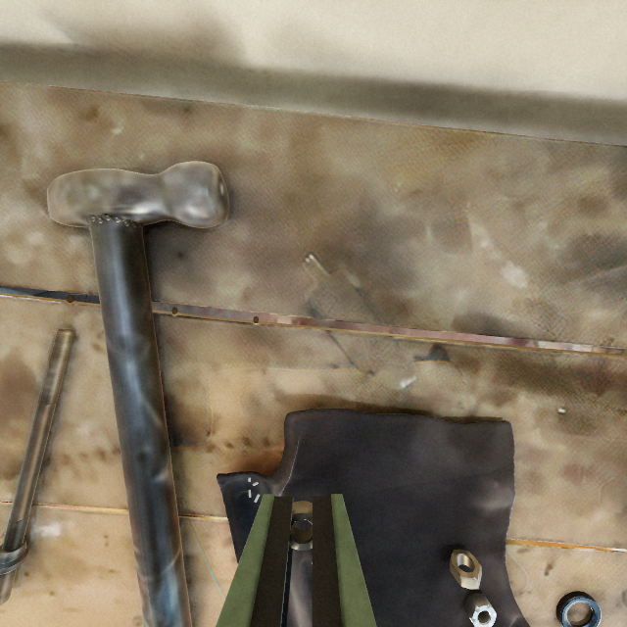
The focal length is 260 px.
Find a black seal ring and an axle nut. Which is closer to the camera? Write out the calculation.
Black seal ring: at (565, 601), depth: about 18.6 cm
Axle nut: at (473, 581), depth: about 16.0 cm
Depths: 16.0 < 18.6
Closer to the camera: axle nut
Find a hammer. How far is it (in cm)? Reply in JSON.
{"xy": [120, 236], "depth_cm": 14.8}
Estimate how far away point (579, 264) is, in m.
0.177
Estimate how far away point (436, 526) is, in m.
0.177
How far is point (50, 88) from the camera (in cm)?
16.7
